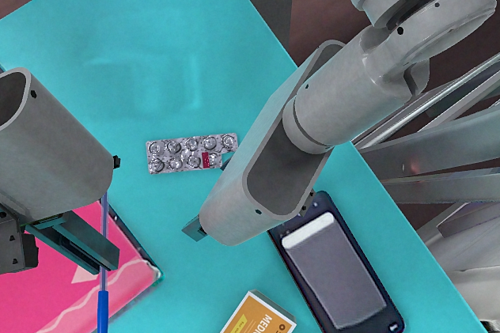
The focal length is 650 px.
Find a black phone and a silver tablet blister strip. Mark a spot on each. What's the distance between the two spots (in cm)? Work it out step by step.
Black phone: at (307, 244), depth: about 67.6 cm
Silver tablet blister strip: at (179, 159), depth: about 68.7 cm
Gap across the image: about 16.0 cm
Depth gap = 68.7 - 67.6 = 1.1 cm
Straight-line distance = sqrt(gap across the image^2 + depth gap^2) = sqrt(16.0^2 + 1.1^2) = 16.0 cm
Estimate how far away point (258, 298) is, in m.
0.64
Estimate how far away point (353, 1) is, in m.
0.36
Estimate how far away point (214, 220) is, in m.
0.49
